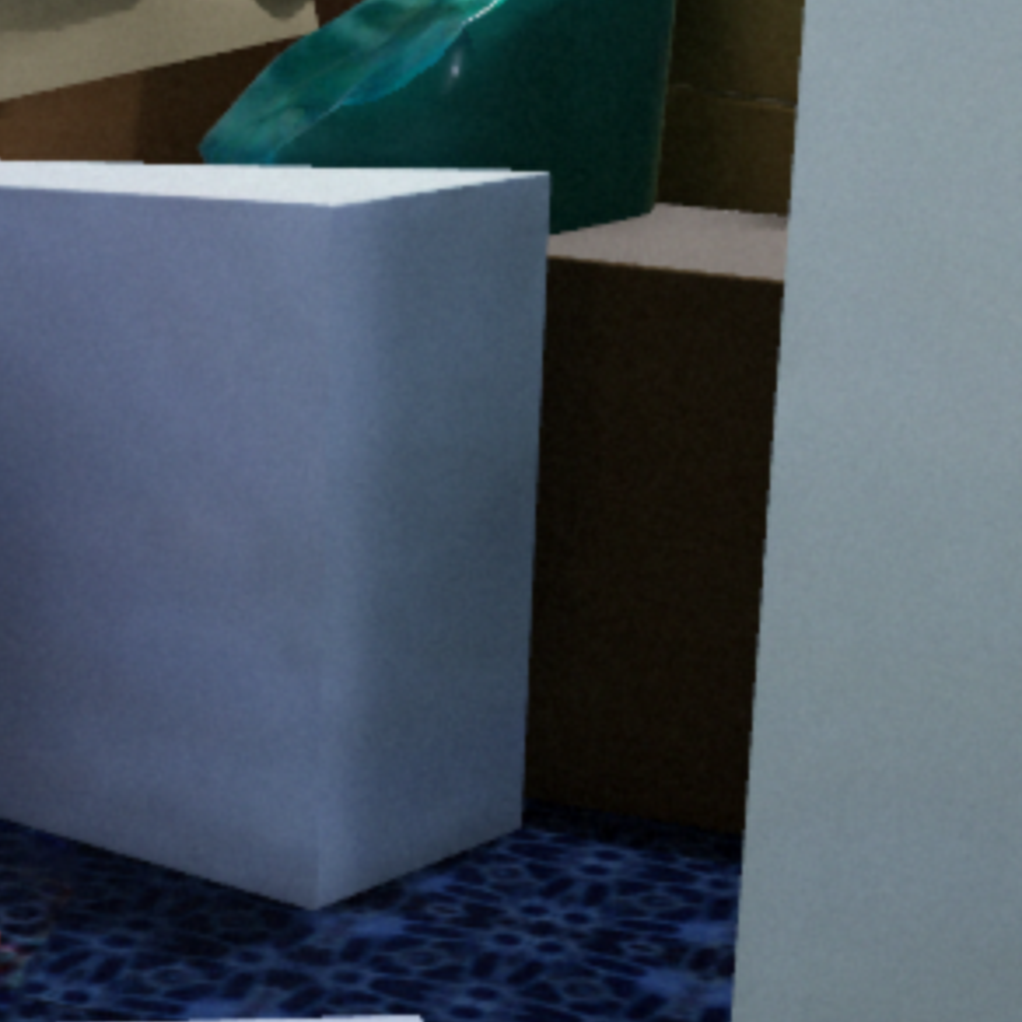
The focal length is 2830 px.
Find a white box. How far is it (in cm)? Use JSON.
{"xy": [43, 491], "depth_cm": 156.2}
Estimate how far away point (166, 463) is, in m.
1.51
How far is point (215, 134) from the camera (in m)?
1.66
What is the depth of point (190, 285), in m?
1.48
